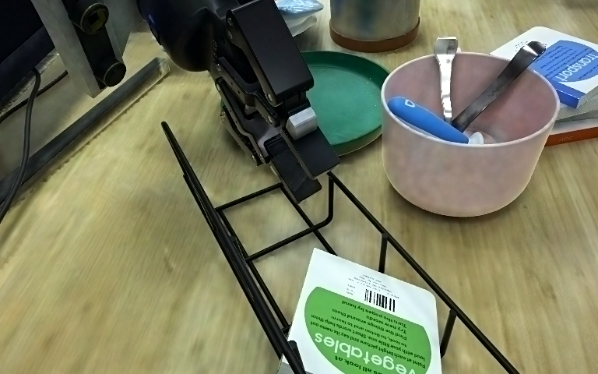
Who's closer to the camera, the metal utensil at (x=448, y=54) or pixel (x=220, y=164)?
The metal utensil at (x=448, y=54)

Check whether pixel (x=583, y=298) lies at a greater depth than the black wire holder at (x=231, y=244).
Yes

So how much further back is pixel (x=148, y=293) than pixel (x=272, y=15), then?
Approx. 3.5 inches

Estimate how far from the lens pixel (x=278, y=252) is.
Approx. 14.5 inches

